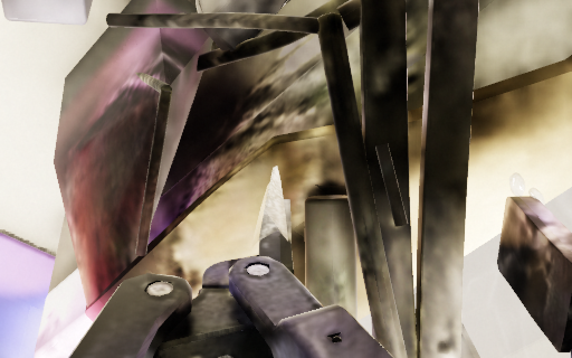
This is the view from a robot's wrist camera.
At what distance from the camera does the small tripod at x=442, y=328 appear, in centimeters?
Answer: 17.1 cm
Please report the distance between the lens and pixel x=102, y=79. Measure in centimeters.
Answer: 24.5 cm
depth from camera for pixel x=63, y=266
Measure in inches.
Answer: 12.4 in
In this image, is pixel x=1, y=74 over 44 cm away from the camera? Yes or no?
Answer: No
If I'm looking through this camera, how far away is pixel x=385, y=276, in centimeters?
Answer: 16.4 cm
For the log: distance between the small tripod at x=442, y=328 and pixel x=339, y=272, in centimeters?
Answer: 3.8 cm
